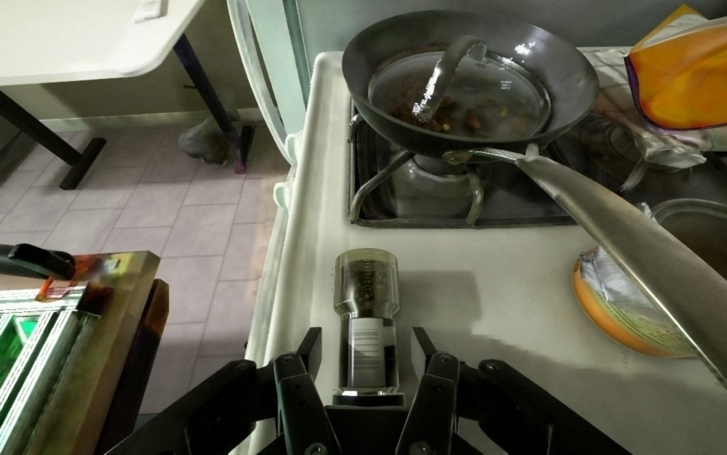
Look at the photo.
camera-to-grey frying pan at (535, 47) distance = 25 cm
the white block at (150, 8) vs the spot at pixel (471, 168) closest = the spot at pixel (471, 168)
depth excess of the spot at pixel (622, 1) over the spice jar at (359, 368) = 21 cm
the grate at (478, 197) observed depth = 20 cm
